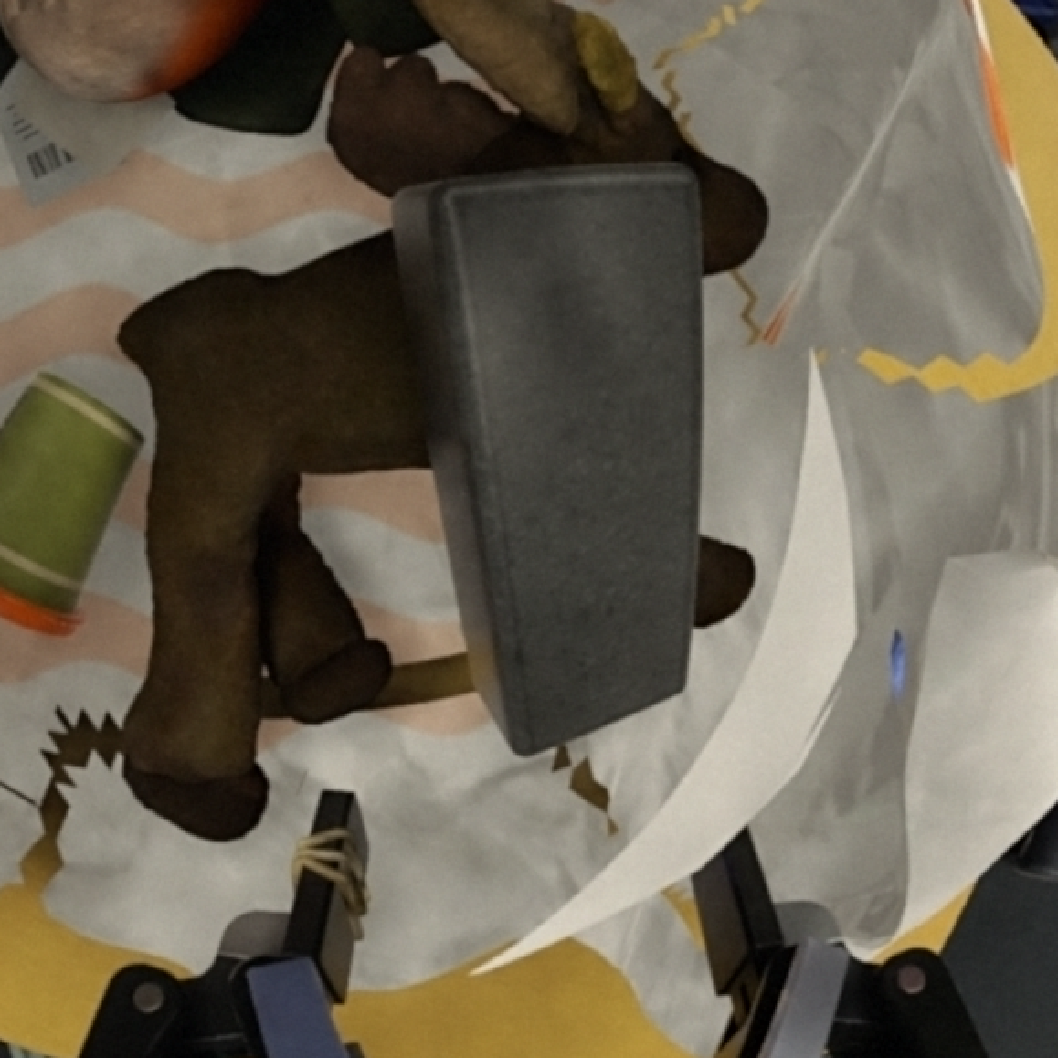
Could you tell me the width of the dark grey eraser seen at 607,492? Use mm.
I'd say 54 millimeters.
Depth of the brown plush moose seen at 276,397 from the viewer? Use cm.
I'd say 12.0 centimeters.
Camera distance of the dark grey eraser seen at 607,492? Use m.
It's roughly 0.120 meters from the lens.
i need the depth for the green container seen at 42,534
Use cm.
Maybe 12.3 centimeters.
